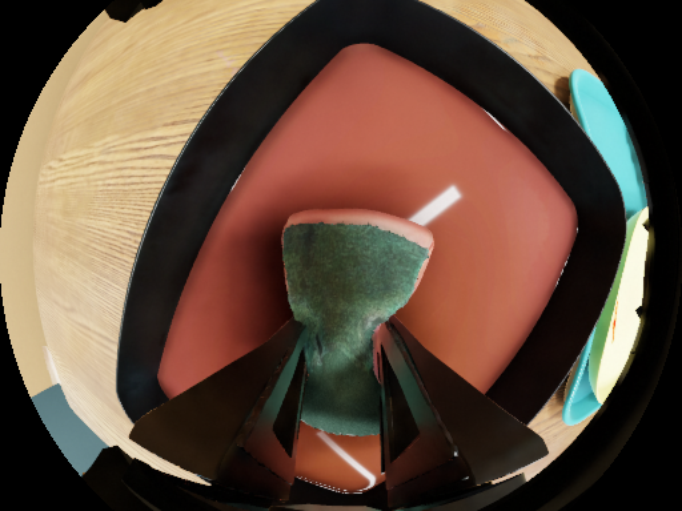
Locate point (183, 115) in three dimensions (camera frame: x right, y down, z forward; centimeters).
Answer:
(-9.8, -8.7, 10.5)

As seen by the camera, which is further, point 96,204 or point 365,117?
point 96,204

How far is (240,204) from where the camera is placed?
0.098m

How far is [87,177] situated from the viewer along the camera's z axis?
11.2 cm

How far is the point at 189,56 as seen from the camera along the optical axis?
101mm

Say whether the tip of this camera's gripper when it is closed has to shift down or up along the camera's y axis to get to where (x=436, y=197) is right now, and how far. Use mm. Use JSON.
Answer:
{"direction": "up", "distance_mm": 53}

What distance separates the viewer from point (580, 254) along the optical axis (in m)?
0.083

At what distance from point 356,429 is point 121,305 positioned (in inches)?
6.93

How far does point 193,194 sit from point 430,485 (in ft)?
0.382

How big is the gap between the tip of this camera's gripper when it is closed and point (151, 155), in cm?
15.6

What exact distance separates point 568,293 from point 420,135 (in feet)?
0.373

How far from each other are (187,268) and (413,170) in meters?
0.114

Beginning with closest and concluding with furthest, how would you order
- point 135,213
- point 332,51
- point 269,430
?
1. point 269,430
2. point 332,51
3. point 135,213

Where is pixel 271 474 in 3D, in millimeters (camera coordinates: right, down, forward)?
(-19, 58, 41)

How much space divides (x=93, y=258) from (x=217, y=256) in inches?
5.75

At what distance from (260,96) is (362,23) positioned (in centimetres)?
6.5

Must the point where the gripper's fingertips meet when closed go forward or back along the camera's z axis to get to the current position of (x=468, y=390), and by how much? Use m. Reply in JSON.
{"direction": "back", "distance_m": 0.056}

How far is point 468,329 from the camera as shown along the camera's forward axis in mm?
98

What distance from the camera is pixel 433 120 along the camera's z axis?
0.298 feet

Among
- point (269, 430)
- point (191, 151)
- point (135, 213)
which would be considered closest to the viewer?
point (269, 430)

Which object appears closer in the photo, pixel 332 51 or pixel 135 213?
pixel 332 51

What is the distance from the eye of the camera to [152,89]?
10.4cm

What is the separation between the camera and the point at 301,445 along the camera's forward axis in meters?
0.108

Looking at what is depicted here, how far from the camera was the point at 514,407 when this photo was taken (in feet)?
0.253

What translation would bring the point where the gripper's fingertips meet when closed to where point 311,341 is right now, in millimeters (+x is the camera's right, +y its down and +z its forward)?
(-12, 2, -19)

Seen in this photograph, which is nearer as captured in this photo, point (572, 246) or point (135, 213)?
point (572, 246)

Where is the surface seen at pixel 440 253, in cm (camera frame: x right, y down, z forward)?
(4.3, -0.1, 9.6)
